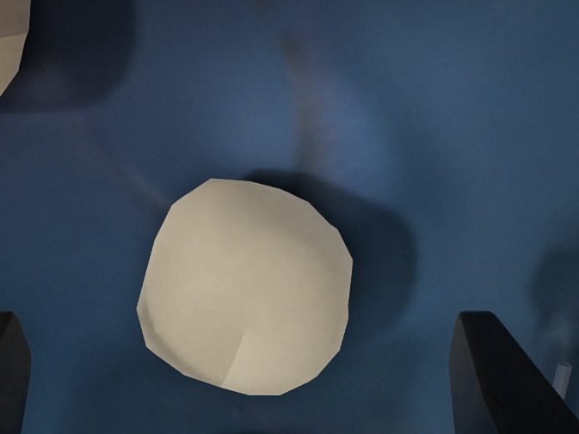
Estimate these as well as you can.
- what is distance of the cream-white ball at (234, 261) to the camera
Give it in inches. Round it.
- 4 inches
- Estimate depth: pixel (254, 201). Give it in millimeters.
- 108 millimeters
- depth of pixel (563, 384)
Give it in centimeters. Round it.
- 13 centimeters
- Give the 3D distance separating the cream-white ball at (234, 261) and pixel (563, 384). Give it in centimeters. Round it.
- 6 centimeters
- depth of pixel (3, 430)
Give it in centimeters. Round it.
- 9 centimeters
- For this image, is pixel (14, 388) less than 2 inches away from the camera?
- no
